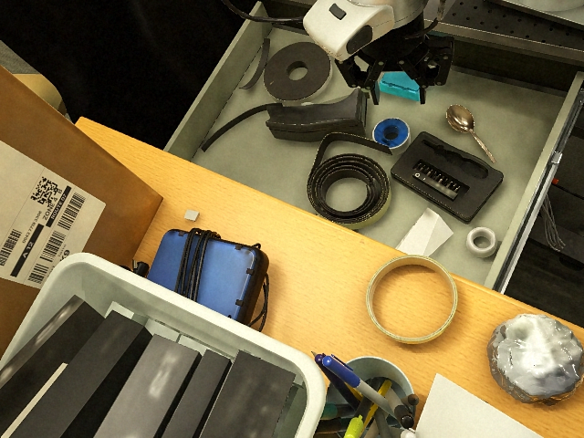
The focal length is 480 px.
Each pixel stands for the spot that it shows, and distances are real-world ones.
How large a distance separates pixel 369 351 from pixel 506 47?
446 millimetres

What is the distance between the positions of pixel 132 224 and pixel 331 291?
0.807ft

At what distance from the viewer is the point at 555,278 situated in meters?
1.330

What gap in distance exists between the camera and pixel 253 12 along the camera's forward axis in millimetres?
814

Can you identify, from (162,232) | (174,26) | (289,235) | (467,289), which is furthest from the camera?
(174,26)

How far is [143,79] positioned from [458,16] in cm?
72.1

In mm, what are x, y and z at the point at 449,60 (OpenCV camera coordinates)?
(182, -183, 557)

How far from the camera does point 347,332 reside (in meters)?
0.479

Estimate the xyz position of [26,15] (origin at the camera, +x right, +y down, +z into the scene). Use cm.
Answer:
(-44.6, -34.2, 80.9)

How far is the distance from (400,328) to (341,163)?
30.2cm

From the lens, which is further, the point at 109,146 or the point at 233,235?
the point at 109,146

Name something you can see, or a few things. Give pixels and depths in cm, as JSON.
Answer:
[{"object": "coiled black strip", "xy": [357, 161], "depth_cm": 69.1}, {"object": "dark grey box", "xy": [243, 389], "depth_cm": 32.5}, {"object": "curved strip", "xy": [266, 49], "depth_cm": 83.6}]

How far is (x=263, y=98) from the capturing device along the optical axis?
816mm

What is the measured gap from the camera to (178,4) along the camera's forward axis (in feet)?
3.584

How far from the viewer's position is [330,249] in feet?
1.695

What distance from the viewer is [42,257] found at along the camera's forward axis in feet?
1.516

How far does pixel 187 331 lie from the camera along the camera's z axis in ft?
1.532

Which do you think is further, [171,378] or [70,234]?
[70,234]
